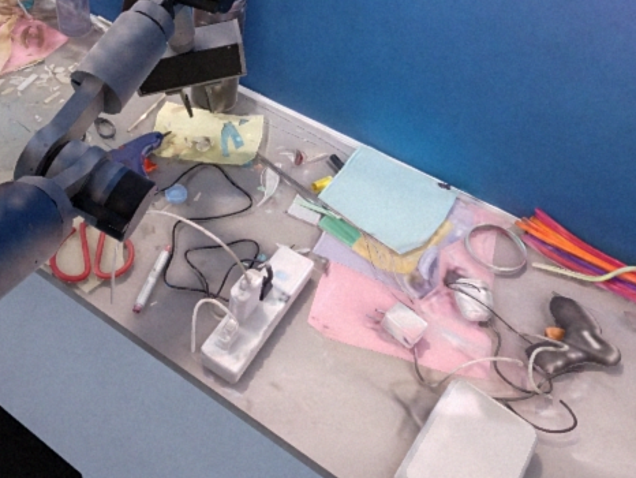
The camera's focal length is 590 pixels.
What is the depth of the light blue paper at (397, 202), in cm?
91.4
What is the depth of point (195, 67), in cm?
82.1
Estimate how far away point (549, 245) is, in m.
0.880
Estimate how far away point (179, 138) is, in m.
0.989
